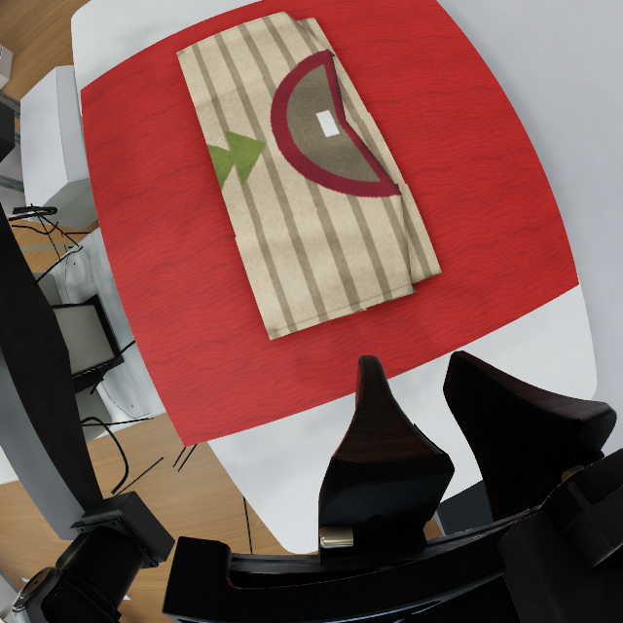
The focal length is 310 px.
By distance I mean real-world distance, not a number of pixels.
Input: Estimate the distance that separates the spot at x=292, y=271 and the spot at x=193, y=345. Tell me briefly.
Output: Best guess: 4.4 inches.
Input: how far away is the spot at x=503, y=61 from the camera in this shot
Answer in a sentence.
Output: The camera is 11.2 inches from the spot at x=503, y=61.
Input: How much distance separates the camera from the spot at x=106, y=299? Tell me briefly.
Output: Approximately 25.9 inches.
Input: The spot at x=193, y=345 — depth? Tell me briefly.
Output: 10.3 inches from the camera.
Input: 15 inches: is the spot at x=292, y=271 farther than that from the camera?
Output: no
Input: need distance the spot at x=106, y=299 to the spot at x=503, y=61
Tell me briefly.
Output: About 36.8 inches, straight-line.
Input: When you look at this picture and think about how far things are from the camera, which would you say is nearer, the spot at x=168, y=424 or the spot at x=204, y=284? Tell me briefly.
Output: the spot at x=204, y=284
